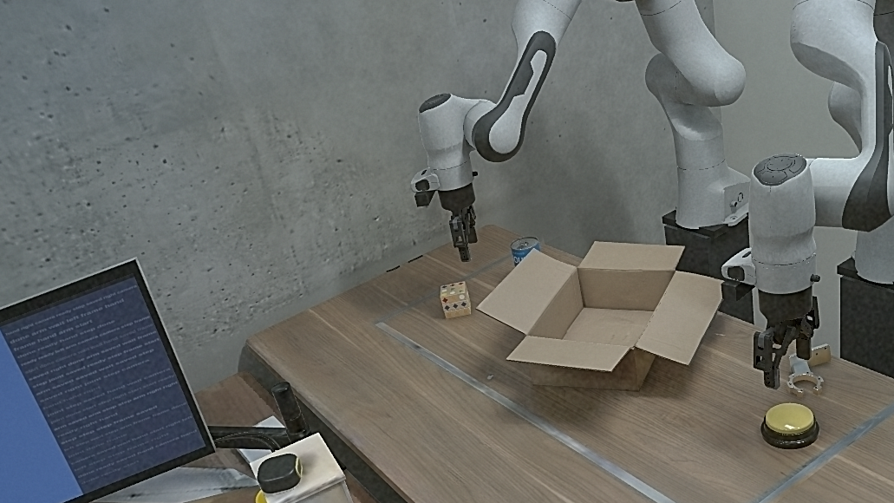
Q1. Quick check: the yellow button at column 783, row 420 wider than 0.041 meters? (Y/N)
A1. Y.

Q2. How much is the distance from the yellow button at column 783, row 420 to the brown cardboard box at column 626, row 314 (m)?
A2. About 0.51 meters.

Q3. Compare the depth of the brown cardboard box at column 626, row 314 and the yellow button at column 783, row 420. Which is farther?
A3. The brown cardboard box.

